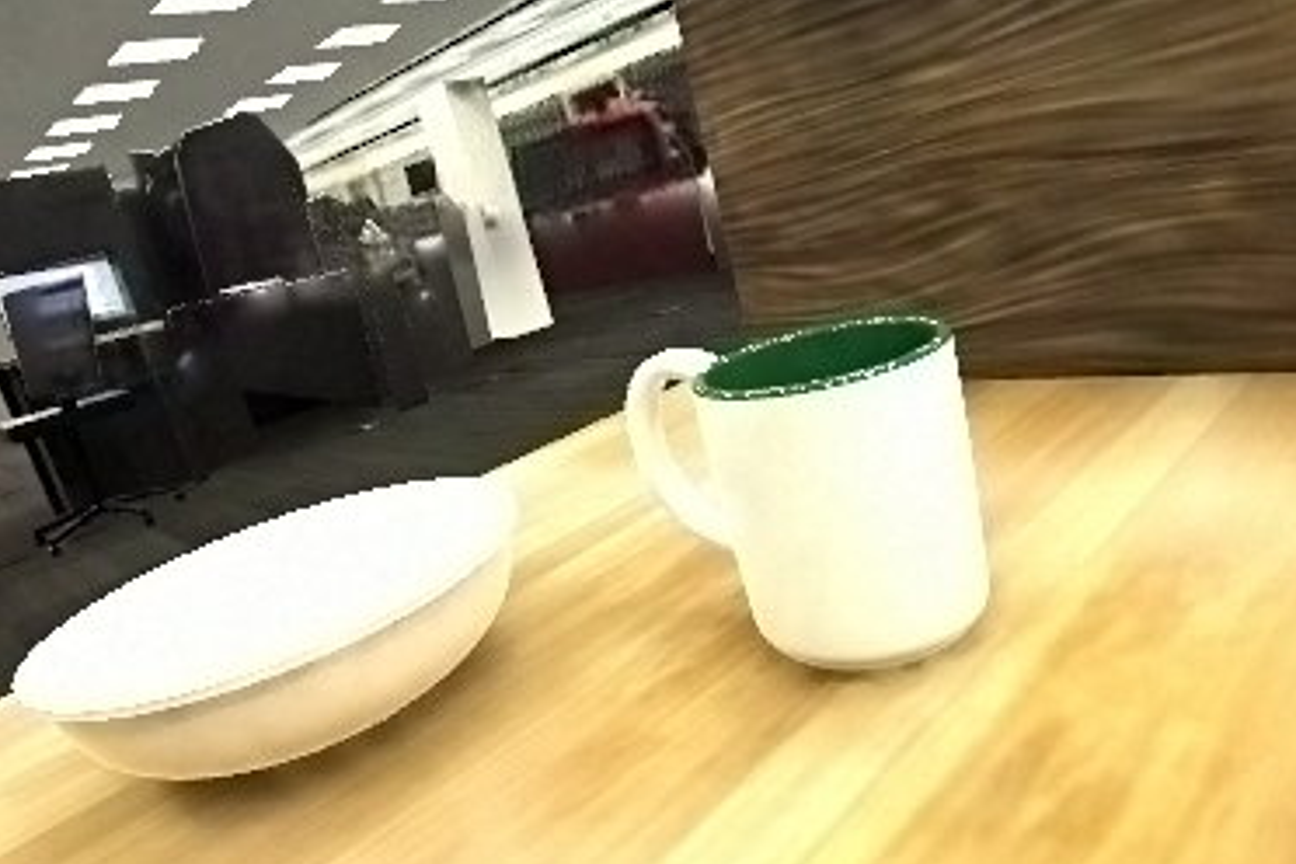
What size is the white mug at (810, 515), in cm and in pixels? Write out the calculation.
Physical size ≈ 10.3 cm
Endpoints: (783, 338), (835, 668)
Apparent size = √((835 − 783)² + (668 − 338)²) = 334 px
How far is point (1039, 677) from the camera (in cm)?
22.7
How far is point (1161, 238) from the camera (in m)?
0.398
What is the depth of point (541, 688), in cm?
28.3
